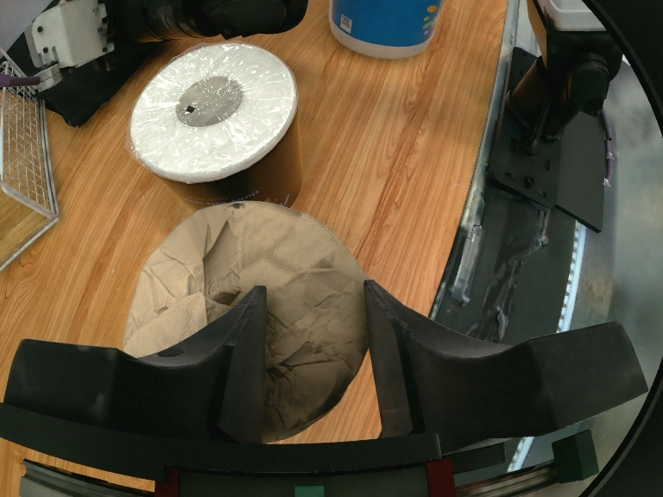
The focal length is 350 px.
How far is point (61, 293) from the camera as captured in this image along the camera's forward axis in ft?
0.802

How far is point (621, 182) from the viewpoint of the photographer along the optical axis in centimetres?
28.7

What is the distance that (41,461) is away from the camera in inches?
7.95

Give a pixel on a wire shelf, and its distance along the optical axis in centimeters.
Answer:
(26, 210), 24.9 centimeters

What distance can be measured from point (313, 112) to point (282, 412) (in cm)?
25.0

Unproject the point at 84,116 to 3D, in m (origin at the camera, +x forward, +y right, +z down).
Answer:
(0.277, -0.258, -0.138)

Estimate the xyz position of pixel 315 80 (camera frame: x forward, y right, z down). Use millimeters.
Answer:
(303, -15, -160)

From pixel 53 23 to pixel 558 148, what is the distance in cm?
46.4

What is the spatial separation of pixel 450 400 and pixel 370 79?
0.311 metres

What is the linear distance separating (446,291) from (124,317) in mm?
259

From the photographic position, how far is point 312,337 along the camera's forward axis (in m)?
0.139

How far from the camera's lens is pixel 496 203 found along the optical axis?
0.275m

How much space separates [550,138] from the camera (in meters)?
0.271

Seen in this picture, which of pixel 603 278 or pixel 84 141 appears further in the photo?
pixel 84 141

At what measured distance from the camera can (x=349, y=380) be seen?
136 millimetres

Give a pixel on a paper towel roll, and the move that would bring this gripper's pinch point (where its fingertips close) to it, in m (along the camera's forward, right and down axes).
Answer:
(223, 150), offset (0.020, -0.048, -0.062)

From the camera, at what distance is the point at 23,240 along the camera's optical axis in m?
0.244

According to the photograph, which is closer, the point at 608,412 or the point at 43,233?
the point at 608,412
